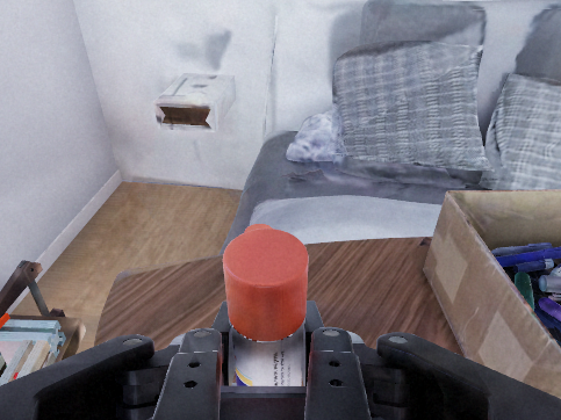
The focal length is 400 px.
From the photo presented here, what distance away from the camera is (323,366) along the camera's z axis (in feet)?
0.298

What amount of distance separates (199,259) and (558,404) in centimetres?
41.4

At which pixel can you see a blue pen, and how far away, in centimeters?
[515,260], 40.4 centimeters

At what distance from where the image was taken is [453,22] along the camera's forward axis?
1464mm

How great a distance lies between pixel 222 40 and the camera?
192.2 cm

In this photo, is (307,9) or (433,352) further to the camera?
(307,9)

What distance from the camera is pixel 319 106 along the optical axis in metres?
2.063

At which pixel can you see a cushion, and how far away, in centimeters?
(434, 101), 134.7 centimeters

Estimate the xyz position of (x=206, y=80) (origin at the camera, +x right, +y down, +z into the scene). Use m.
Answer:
(-0.363, -0.632, 1.949)

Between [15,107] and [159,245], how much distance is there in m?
0.860

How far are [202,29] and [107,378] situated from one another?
203.3cm

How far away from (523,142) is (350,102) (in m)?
0.617

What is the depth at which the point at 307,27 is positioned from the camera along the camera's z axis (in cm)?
184.5

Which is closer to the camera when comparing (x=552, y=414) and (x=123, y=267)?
(x=552, y=414)

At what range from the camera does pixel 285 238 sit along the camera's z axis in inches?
5.12

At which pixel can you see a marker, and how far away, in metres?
(556, 287), 0.372 metres

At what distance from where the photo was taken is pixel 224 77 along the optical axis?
1993 mm

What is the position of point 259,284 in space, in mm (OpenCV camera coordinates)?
(-6, 21, 114)

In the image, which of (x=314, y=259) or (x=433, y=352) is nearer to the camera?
(x=433, y=352)

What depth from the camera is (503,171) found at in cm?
142.7

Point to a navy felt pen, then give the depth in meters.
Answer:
[538,266], 0.400 meters
